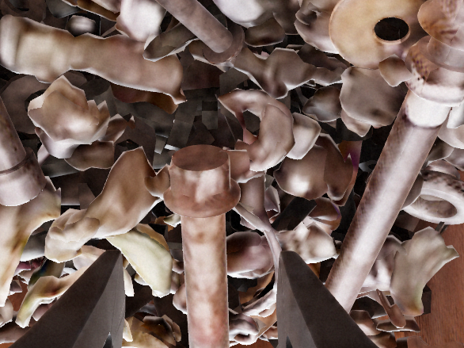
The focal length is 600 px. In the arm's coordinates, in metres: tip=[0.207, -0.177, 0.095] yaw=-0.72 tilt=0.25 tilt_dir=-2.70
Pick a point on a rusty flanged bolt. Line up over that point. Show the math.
Rusty flanged bolt: pixel (212, 186)
Spot straight below the gripper: (212, 195)
Gap right in the picture ≈ 0.000 m
Gap up in the picture ≈ 0.001 m
Picture right, in the arm's axes = (cos(yaw), sin(yaw)) = (cos(-0.72), sin(-0.72)) = (0.752, -0.659)
Picture up, in the arm's axes = (-sin(yaw), cos(yaw)) = (0.659, 0.752)
Move = gap right × picture right + gap up × picture up = 0.000 × (0.752, -0.659) + 0.001 × (0.659, 0.752) = (0.001, 0.001) m
New position = tip + move = (0.207, -0.177) + (0.001, 0.001) = (0.208, -0.176) m
Distance to move = √(0.001² + 0.001²) = 0.001 m
Lined up to begin with (within 0.02 m)? 0.001 < 0.02, so yes
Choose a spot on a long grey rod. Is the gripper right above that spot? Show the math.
Long grey rod: pixel (421, 110)
Spot straight below the gripper: (212, 195)
Gap right in the picture ≈ 0.040 m
Gap up in the picture ≈ 0.021 m
Picture right, in the arm's axes = (cos(yaw), sin(yaw)) = (cos(-0.72), sin(-0.72)) = (0.752, -0.659)
Picture up, in the arm's axes = (-sin(yaw), cos(yaw)) = (0.659, 0.752)
Move = gap right × picture right + gap up × picture up = 0.040 × (0.752, -0.659) + 0.021 × (0.659, 0.752) = (0.044, -0.011) m
New position = tip + move = (0.207, -0.177) + (0.044, -0.011) = (0.251, -0.188) m
Distance to move = √(0.044² + (-0.011)²) = 0.045 m
Lined up (within 0.02 m)? 0.045 ≥ 0.02, so no
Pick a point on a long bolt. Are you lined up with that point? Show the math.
Long bolt: pixel (186, 3)
Spot straight below the gripper: (212, 195)
Gap right in the picture ≈ -0.009 m
Gap up in the picture ≈ 0.031 m
Picture right, in the arm's axes = (cos(yaw), sin(yaw)) = (cos(-0.72), sin(-0.72)) = (0.752, -0.659)
Picture up, in the arm's axes = (-sin(yaw), cos(yaw)) = (0.659, 0.752)
Move = gap right × picture right + gap up × picture up = -0.009 × (0.752, -0.659) + 0.031 × (0.659, 0.752) = (0.014, 0.029) m
New position = tip + move = (0.207, -0.177) + (0.014, 0.029) = (0.221, -0.148) m
Distance to move = √(0.014² + 0.029²) = 0.032 m
Lined up (within 0.02 m)? 0.032 ≥ 0.02, so no
